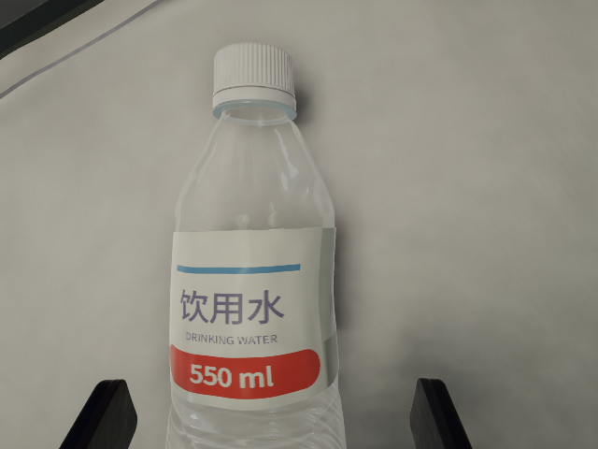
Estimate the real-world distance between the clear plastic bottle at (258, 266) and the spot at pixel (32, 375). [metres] 0.151 m
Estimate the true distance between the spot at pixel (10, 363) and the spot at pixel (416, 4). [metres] 0.260 m
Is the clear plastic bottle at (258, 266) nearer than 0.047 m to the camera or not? no
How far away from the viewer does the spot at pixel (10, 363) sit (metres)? 0.171 m
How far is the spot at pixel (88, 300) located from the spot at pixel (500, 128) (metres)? 0.216 m
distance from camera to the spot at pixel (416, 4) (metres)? 0.160 m
